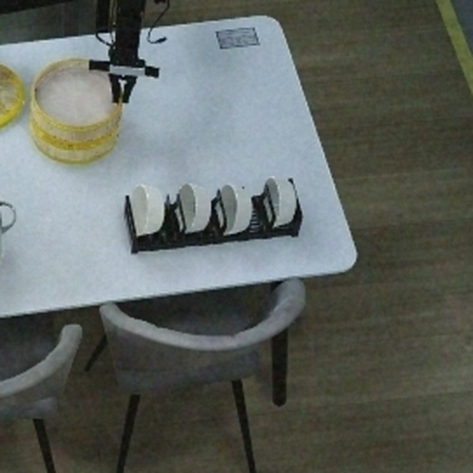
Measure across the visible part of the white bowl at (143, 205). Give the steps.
Physical span ≈ 10.2 cm
Edges: (147, 187), (147, 233)
Span in pixels = 233 - 187 = 46 px
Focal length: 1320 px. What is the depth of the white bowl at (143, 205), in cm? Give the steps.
Distance = focal length · physical span / span in pixels = 1320 · 10.2 / 46 = 292.7 cm
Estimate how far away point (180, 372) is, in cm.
316.8
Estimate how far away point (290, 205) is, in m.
2.96
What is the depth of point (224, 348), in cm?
269.6
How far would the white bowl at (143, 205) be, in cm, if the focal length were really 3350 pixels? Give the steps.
Distance = focal length · physical span / span in pixels = 3350 · 10.2 / 46 = 742.8 cm
